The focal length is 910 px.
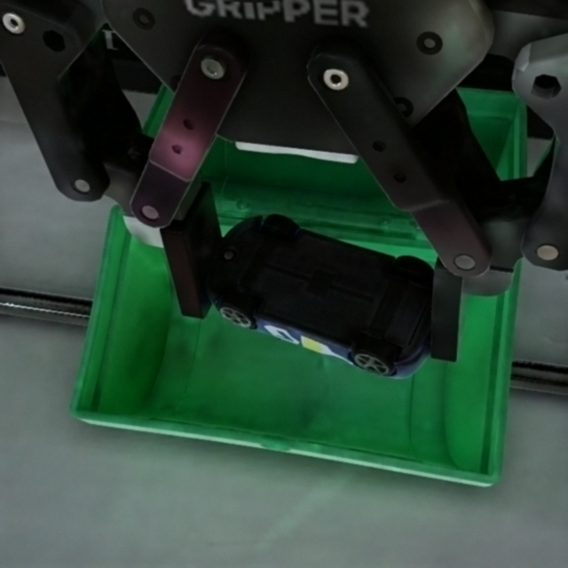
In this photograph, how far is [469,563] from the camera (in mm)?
287

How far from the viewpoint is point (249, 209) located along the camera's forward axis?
0.999 feet

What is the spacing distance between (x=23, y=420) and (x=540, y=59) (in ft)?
0.739

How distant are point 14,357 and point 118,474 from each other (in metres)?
0.067

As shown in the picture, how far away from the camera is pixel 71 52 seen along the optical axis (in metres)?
0.204

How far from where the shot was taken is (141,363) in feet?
1.058

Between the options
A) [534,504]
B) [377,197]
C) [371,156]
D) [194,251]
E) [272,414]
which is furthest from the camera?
[377,197]

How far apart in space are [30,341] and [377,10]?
219 mm

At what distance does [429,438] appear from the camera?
12.36 inches

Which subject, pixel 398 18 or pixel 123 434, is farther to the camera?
pixel 123 434

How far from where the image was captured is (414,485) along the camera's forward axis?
30.5 cm

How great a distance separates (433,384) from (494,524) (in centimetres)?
5.2

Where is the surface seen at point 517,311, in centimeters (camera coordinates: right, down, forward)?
(9.1, 1.1, 35.6)

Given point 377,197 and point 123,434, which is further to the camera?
point 377,197

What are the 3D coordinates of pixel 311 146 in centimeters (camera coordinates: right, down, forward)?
(0.6, -3.1, 20.6)

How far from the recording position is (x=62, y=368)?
338mm

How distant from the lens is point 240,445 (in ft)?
1.035
